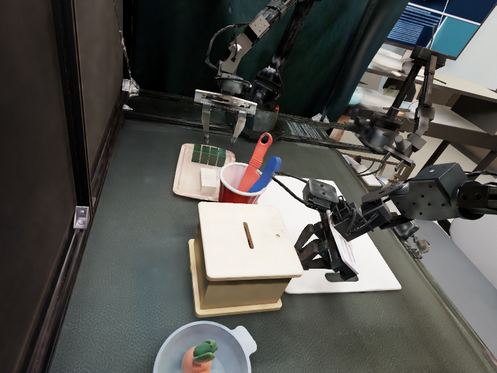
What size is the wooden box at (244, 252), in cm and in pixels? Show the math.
Physical size ≈ 18.3 cm
Edge pixels: (240, 203), (250, 312)
Size in the image = sqrt((250 - 240)^2 + (312 - 203)^2) = 109 px
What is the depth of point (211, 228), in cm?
45.7
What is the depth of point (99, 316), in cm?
42.0
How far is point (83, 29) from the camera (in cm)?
47.3
